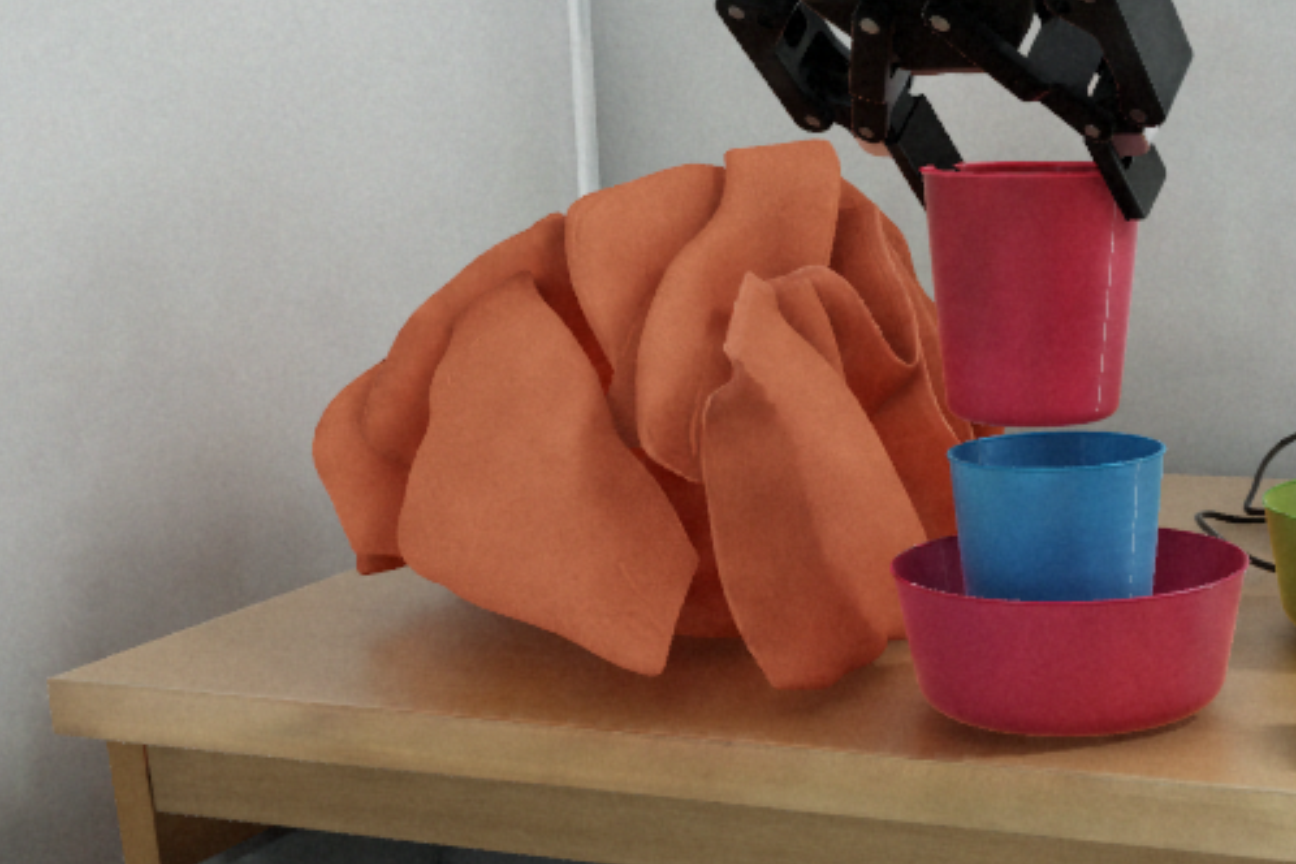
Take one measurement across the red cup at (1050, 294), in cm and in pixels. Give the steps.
Physical size ~ 6.3 cm
Edges: (934, 294), (1131, 294)
Apparent size = 1131 - 934 = 197 px
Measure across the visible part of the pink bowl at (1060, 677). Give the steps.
Physical size ~ 10.5 cm
Edges: (908, 638), (1235, 629)
Apparent size = sqrt((1235 - 908)**2 + (638 - 629)**2) = 327 px
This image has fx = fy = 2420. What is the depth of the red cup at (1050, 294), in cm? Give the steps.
Depth = focal length * physical size / apparent size = 2420 * 6.3 / 197 = 77.4 cm
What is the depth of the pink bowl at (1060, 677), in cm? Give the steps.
Depth = focal length * physical size / apparent size = 2420 * 10.5 / 327 = 77.7 cm
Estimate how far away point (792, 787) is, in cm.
77.1
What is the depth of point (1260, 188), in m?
1.202
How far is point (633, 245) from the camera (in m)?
0.978
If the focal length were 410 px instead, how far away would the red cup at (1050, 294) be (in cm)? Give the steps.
Depth = focal length * physical size / apparent size = 410 * 6.3 / 197 = 13.1 cm
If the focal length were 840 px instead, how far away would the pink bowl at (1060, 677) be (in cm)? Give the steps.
Depth = focal length * physical size / apparent size = 840 * 10.5 / 327 = 27.0 cm
